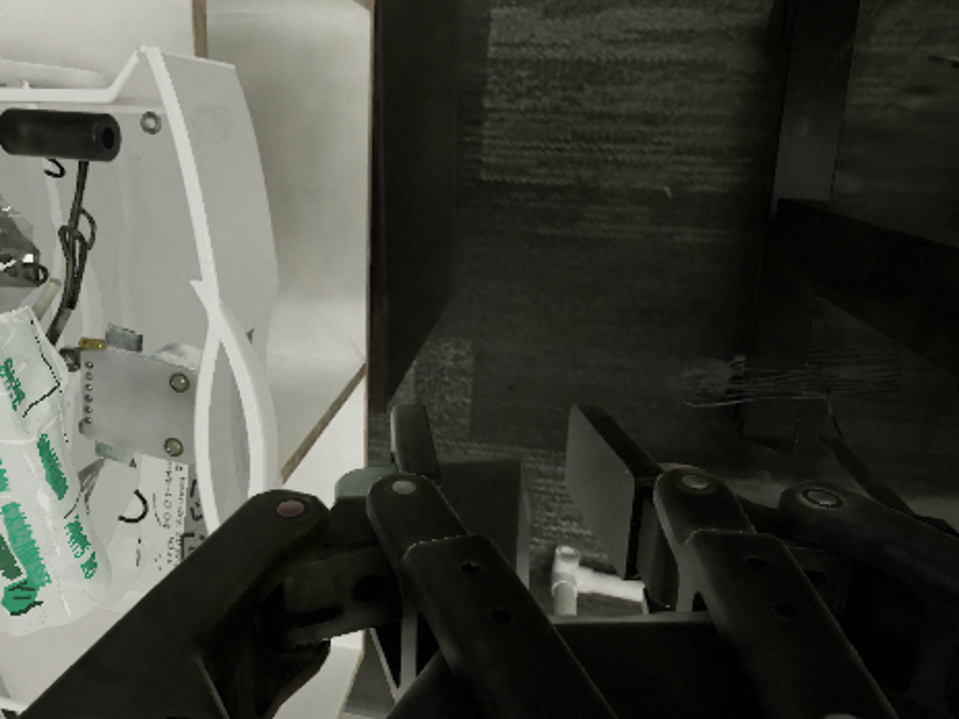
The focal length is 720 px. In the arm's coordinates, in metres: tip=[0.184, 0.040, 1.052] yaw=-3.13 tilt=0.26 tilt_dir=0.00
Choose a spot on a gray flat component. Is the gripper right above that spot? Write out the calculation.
Gray flat component: at (110, 381)
Spot straight below the gripper: (537, 178)
Offset right in the picture ~ -0.097 m
Offset up in the picture ~ 0.006 m, after correcting for the viewing angle (in raw pixels, the point is below the landing spot)
Picture right, in the arm's axes = (cos(yaw), sin(yaw)) = (cos(-3.13), sin(-3.13)) = (-1.000, -0.012)
Picture up, in the arm's axes = (-sin(yaw), cos(yaw)) = (0.012, -1.000)
Move = offset right * picture right + offset up * picture up = -0.097 * (-1.000, -0.012) + 0.006 * (0.012, -1.000) = (0.097, -0.005) m
Target = tip + move = (0.184, 0.040) + (0.097, -0.005) = (0.281, 0.035) m
Distance to move = sqrt(0.097**2 + (-0.005)**2) = 0.097 m
Lined up (within 0.02 m)? 0.097 >= 0.02, so no
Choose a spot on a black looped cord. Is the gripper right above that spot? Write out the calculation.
Black looped cord: at (73, 269)
Spot straight below the gripper: (537, 178)
Offset right in the picture ~ -0.114 m
Offset up in the picture ~ 0.032 m, after correcting for the viewing angle (in raw pixels, the point is below the landing spot)
Picture right, in the arm's axes = (cos(yaw), sin(yaw)) = (cos(-3.13), sin(-3.13)) = (-1.000, -0.012)
Picture up, in the arm's axes = (-sin(yaw), cos(yaw)) = (0.012, -1.000)
Move = offset right * picture right + offset up * picture up = -0.114 * (-1.000, -0.012) + 0.032 * (0.012, -1.000) = (0.114, -0.031) m
Target = tip + move = (0.184, 0.040) + (0.114, -0.031) = (0.298, 0.009) m
Distance to move = sqrt(0.114**2 + (-0.031)**2) = 0.118 m
Lined up (within 0.02 m)? 0.118 >= 0.02, so no
